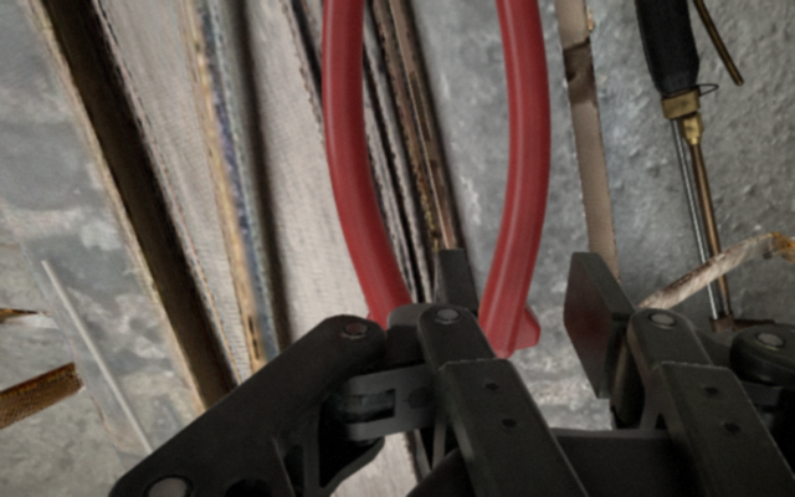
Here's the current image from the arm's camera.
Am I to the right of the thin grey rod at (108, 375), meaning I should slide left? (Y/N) Y.
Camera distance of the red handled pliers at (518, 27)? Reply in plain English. Roughly 159 mm.
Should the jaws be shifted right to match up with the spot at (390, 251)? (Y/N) N.
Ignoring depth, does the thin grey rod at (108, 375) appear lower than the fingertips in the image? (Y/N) Y.
